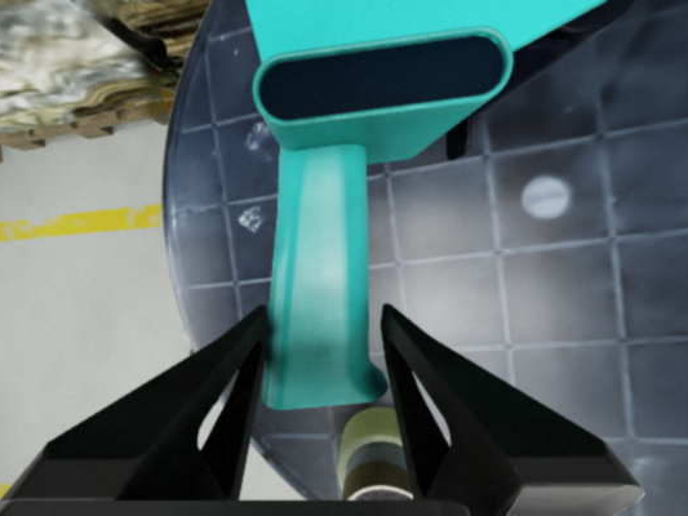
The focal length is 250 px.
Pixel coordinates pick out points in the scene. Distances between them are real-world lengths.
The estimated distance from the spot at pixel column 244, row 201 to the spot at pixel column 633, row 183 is 40.7 cm.
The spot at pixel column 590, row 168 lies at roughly 27.6 cm from the camera.
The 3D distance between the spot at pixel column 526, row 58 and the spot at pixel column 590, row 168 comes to 27.1 cm.
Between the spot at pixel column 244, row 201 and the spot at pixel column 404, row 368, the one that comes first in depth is the spot at pixel column 404, row 368.
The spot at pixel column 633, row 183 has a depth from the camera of 27.4 cm.
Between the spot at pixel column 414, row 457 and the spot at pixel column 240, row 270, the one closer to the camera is the spot at pixel column 414, row 457.
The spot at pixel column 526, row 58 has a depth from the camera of 8.2 cm.
